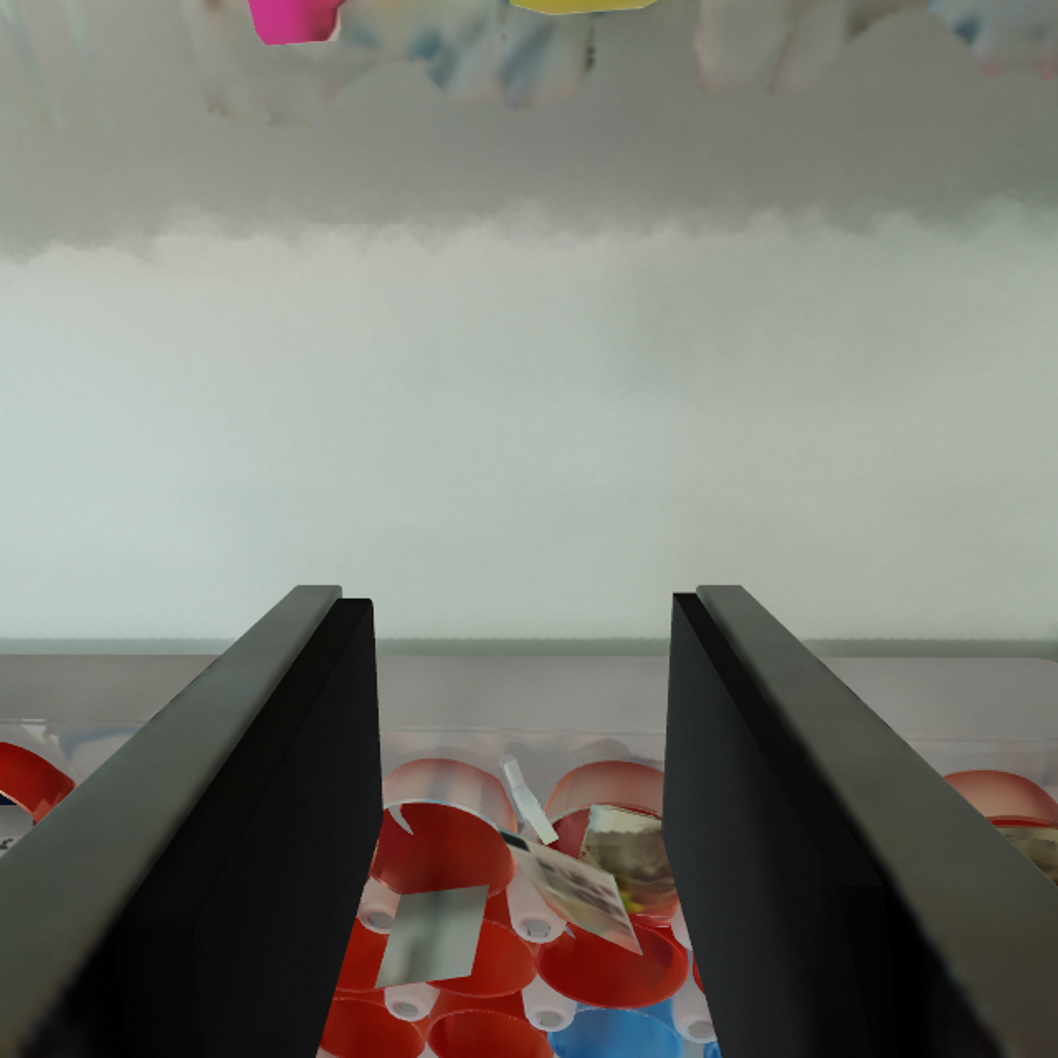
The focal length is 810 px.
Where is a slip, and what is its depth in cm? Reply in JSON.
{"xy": [438, 929], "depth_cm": 14.9}
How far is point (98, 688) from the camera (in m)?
0.168
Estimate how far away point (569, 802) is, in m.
0.140
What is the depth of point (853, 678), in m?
0.149
